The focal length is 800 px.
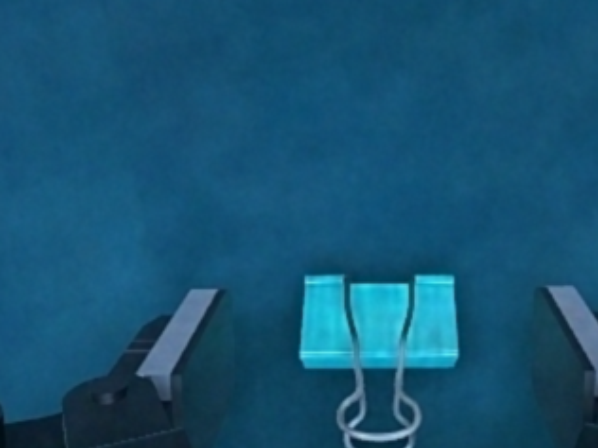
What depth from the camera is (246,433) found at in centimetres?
17.7

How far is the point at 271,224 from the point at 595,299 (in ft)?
0.236

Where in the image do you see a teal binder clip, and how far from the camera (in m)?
(409,314), 0.162 m

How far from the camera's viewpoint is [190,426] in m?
0.126

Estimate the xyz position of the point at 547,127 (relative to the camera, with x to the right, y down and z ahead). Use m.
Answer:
(0.054, -0.021, 0.168)

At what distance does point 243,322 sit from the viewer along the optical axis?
0.579 ft

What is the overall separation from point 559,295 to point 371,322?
40mm

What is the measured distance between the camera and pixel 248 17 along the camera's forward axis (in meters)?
0.174

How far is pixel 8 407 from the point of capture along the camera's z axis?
0.599ft

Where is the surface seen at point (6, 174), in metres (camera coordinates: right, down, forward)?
(-0.062, -0.011, 0.181)

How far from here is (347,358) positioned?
0.529ft

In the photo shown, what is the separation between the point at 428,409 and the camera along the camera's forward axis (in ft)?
0.568

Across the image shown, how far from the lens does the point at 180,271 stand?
178 millimetres
